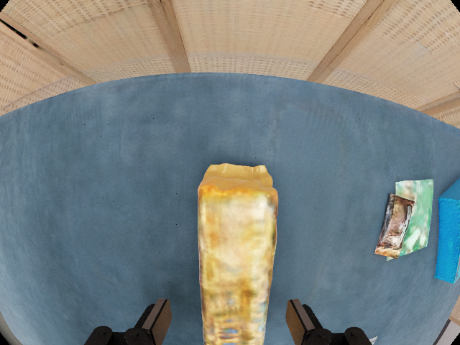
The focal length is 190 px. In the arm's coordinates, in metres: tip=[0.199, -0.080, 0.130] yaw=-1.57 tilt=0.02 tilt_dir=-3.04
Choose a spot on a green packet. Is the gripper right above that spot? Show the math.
Green packet: pixel (425, 190)
Going straight down, the gripper lands at: (228, 277)
Offset right in the image ≈ 0.260 m
Offset up in the image ≈ 0.075 m
Image right, in the arm's axes = (cos(yaw), sin(yaw)) = (cos(-1.57), sin(-1.57)) = (0.001, -1.000)
Image up, in the arm's axes = (-sin(yaw), cos(yaw)) = (1.000, 0.001)
Move = offset right × image right + offset up × image up = 0.260 × (0.001, -1.000) + 0.075 × (1.000, 0.001) = (0.075, -0.260) m
New position = tip + move = (0.199, -0.080) + (0.075, -0.260) = (0.274, -0.340) m
Distance to move = √(0.075² + (-0.260)²) = 0.271 m
Lined up (within 0.02 m)? 0.271 ≥ 0.02, so no
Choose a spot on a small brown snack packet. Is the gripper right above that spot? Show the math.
Small brown snack packet: pixel (391, 243)
Going straight down, the gripper lands at: (228, 277)
Offset right in the image ≈ 0.194 m
Offset up in the image ≈ 0.015 m
Image right, in the arm's axes = (cos(yaw), sin(yaw)) = (cos(-1.57), sin(-1.57)) = (0.001, -1.000)
Image up, in the arm's axes = (-sin(yaw), cos(yaw)) = (1.000, 0.001)
Move = offset right × image right + offset up × image up = 0.194 × (0.001, -1.000) + 0.015 × (1.000, 0.001) = (0.015, -0.194) m
New position = tip + move = (0.199, -0.080) + (0.015, -0.194) = (0.214, -0.274) m
Distance to move = √(0.015² + (-0.194)²) = 0.195 m
Lined up (within 0.02 m)? 0.195 ≥ 0.02, so no
